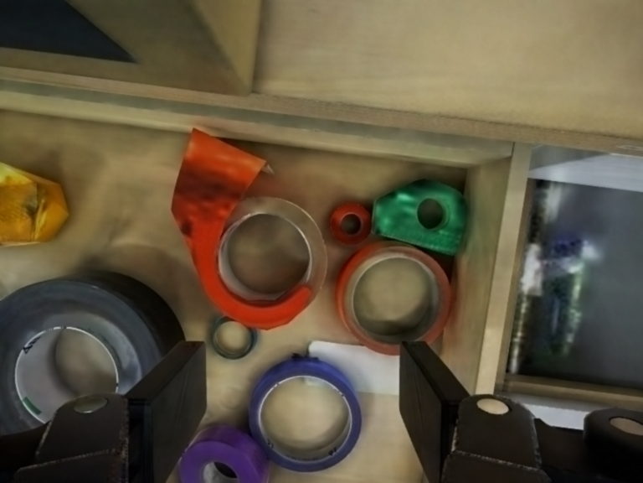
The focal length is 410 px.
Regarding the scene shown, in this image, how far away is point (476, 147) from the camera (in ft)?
0.859

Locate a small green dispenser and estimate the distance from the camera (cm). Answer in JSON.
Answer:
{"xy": [399, 212], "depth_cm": 31.9}

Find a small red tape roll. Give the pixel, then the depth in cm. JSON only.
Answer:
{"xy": [348, 239], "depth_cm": 33.3}

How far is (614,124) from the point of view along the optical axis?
0.191 m

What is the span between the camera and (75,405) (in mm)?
70

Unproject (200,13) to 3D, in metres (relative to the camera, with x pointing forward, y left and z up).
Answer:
(0.112, 0.033, 0.063)

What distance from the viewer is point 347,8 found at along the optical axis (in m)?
0.188

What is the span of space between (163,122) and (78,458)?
11.36 inches

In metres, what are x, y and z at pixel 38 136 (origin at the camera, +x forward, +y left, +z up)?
(0.342, 0.236, 0.088)

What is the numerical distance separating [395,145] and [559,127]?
0.106m

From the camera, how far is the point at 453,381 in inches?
3.41

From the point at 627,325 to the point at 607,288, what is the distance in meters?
0.047

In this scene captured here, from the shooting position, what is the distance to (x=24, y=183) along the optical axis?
297 millimetres

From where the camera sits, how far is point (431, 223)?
344 millimetres

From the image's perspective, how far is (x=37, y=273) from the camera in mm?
350

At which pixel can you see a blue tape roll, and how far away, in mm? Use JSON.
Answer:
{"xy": [301, 462], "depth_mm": 343}

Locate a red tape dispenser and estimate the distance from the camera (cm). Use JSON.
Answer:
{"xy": [202, 228], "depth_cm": 29.0}

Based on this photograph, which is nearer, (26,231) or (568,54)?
(568,54)

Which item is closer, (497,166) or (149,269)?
(497,166)

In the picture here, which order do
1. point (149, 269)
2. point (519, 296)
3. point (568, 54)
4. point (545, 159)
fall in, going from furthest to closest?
point (519, 296), point (149, 269), point (545, 159), point (568, 54)

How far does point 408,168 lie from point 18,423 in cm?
36.3
